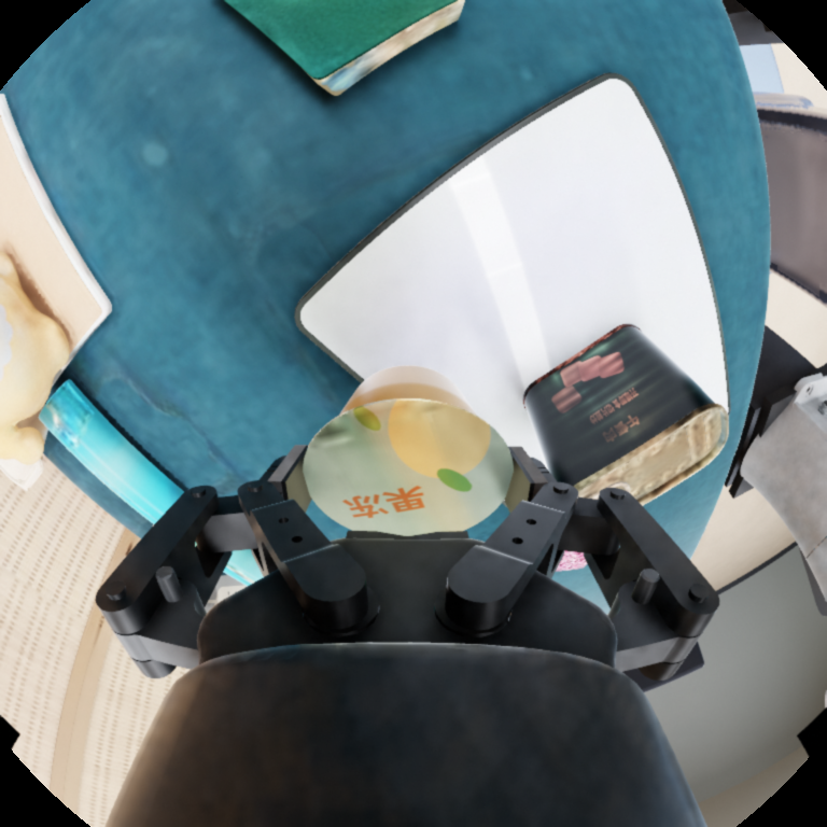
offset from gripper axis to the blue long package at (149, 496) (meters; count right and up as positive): -0.22, -0.07
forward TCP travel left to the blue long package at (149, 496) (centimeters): 7
